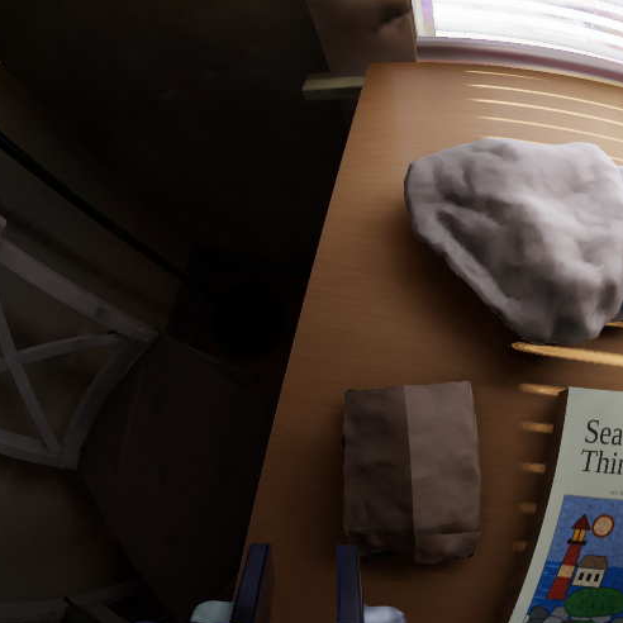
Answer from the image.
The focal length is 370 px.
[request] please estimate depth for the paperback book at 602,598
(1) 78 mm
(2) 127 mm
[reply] 2
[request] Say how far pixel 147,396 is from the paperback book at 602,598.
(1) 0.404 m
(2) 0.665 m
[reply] 2
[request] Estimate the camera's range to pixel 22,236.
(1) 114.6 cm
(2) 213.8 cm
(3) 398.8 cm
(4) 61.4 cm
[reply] 4
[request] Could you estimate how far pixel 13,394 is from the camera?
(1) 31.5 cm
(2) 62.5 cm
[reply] 2
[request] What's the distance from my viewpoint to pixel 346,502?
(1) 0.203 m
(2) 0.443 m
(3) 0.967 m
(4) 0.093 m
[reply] 1
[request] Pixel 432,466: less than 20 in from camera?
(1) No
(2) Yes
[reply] 2
